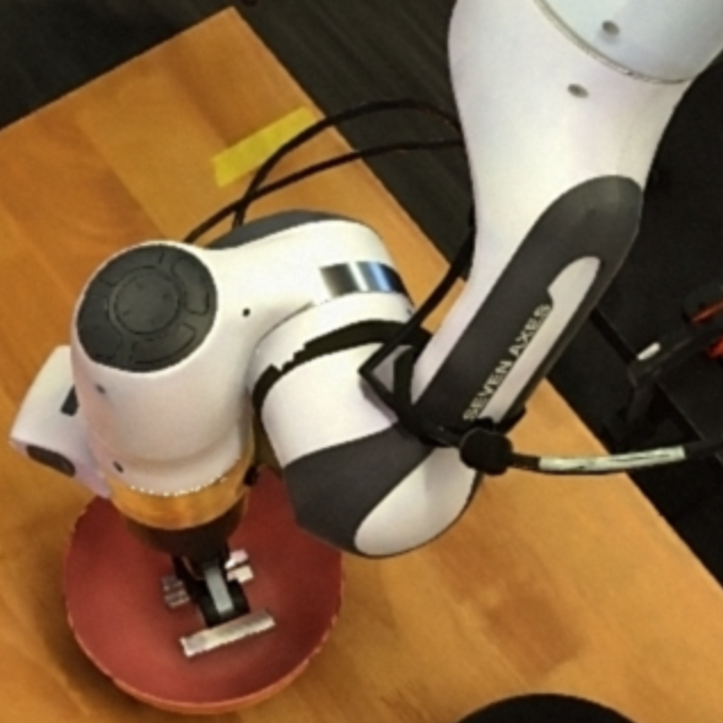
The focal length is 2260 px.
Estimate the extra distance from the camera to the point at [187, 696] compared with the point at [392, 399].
1.0 feet

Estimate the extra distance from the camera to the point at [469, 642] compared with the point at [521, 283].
1.3 feet

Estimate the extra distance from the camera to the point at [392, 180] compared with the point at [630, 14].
4.9 feet

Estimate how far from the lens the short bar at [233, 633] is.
4.6 feet

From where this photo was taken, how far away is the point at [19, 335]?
5.0 feet

